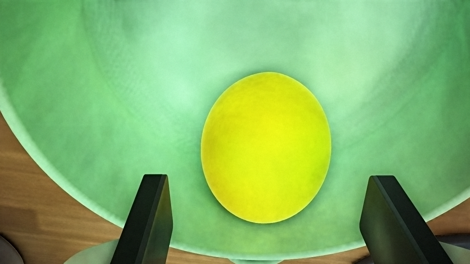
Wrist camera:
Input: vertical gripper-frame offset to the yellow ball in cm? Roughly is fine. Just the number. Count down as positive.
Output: -2
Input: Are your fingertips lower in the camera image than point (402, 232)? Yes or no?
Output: no
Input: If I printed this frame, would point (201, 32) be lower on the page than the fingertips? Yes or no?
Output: no
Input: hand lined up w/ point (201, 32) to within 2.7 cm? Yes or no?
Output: no
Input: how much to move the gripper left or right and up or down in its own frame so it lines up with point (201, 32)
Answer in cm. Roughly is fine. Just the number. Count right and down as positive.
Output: (-2, -4)
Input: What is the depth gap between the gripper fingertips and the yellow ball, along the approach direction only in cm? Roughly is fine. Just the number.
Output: 1
